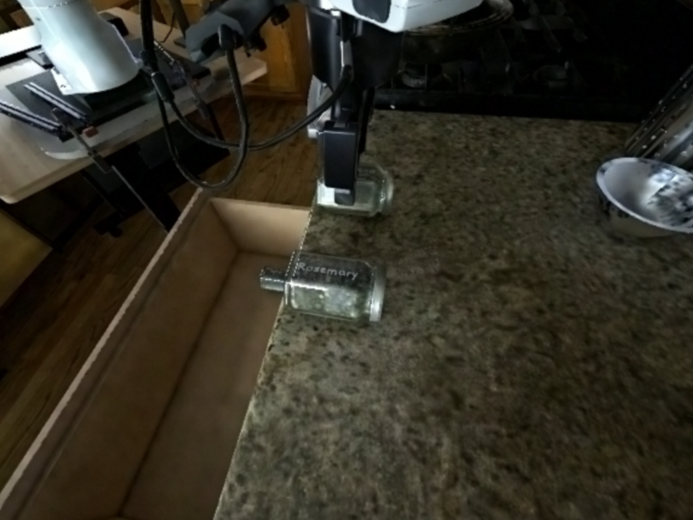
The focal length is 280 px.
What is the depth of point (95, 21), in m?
0.568
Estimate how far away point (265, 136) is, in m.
2.077
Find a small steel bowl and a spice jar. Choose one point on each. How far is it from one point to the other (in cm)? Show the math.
Small steel bowl: pixel (659, 188), depth: about 33.4 cm
Spice jar: pixel (331, 274), depth: about 25.1 cm
Offset across the image: about 39.7 cm
Depth offset = 33.4 - 25.1 = 8.3 cm
Straight-line distance = sqrt(offset across the image^2 + depth offset^2) = sqrt(39.7^2 + 8.3^2) = 40.6 cm
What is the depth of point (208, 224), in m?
0.717
